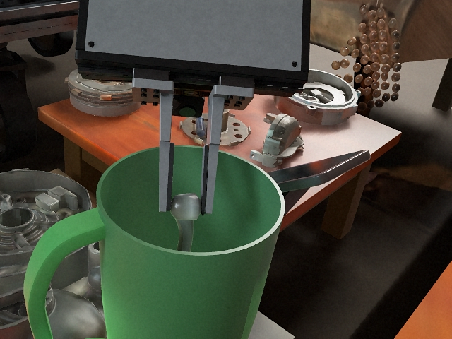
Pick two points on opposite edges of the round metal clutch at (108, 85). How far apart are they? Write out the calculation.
Physical size ≈ 6.9 cm
Edges: (76, 80), (128, 89)
Apparent size = √((128 − 76)² + (89 − 80)²) = 53 px
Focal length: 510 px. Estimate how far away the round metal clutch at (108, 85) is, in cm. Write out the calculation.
Depth = focal length × physical size / apparent size = 510 × 6.9 / 53 = 66.4 cm
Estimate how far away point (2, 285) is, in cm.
44.2
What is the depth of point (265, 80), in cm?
34.8
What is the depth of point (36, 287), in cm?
31.7
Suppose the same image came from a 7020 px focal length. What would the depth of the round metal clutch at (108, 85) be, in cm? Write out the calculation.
Depth = focal length × physical size / apparent size = 7020 × 6.9 / 53 = 913.9 cm
